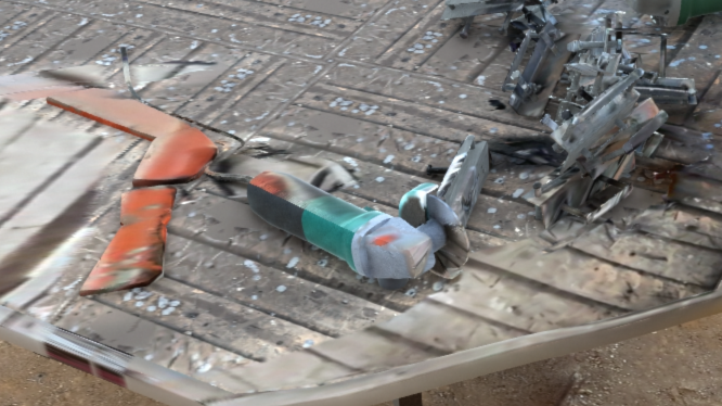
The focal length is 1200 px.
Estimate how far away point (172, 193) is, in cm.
166.5
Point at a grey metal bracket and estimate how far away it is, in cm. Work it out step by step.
Position in the image: (550, 61)
Edge pixels: (516, 112), (556, 29)
Apparent size = sqrt((556 - 516)**2 + (112 - 29)**2) = 92 px
True size ~ 13.6 cm
Depth = focal length * true size / apparent size = 1200 * 13.6 / 92 = 177.4 cm
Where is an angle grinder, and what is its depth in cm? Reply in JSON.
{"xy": [417, 225], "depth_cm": 144.6}
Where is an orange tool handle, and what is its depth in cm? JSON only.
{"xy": [187, 161], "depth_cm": 171.1}
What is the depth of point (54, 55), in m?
2.05
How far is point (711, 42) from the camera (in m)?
1.84
